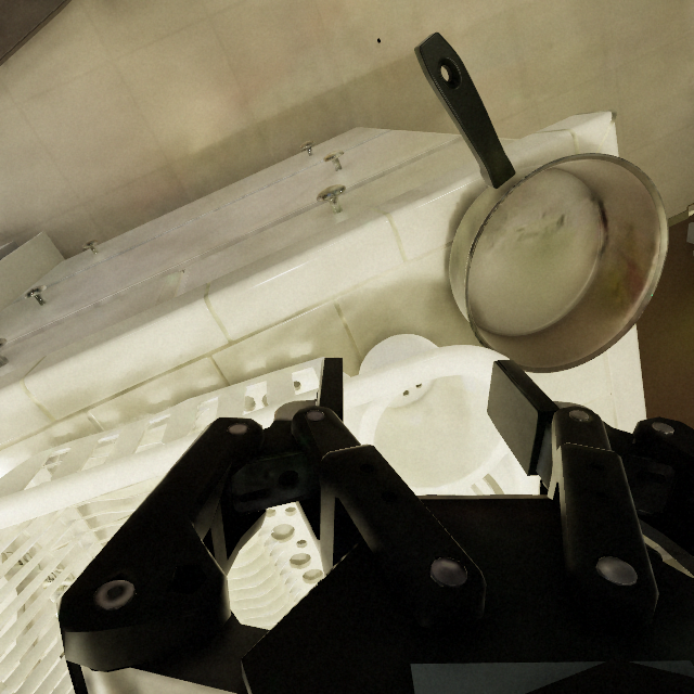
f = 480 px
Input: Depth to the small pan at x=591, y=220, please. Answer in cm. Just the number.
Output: 40.5
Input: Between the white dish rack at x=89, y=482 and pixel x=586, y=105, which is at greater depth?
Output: pixel x=586, y=105
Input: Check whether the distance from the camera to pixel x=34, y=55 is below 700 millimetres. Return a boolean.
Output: False
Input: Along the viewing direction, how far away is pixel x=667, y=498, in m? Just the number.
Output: 0.116
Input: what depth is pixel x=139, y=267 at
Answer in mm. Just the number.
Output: 659
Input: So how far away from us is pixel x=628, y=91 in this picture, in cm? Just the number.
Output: 128.7
